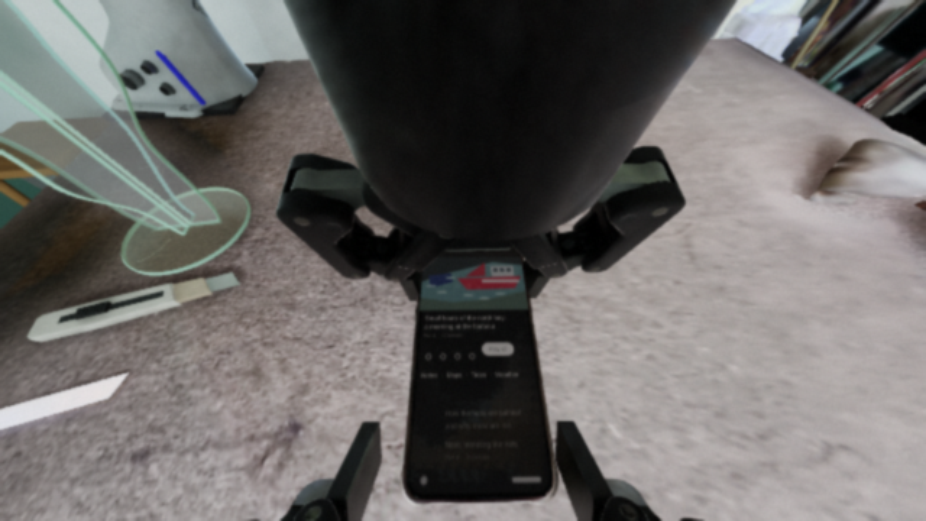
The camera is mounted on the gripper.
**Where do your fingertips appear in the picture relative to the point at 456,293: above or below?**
below

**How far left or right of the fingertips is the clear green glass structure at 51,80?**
0.293 m to the left

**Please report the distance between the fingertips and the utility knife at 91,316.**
0.363 m

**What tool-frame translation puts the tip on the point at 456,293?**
0.007 m to the left, 0.058 m up and 0.039 m forward

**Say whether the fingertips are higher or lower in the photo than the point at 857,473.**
higher

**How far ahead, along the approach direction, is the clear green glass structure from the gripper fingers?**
0.080 m

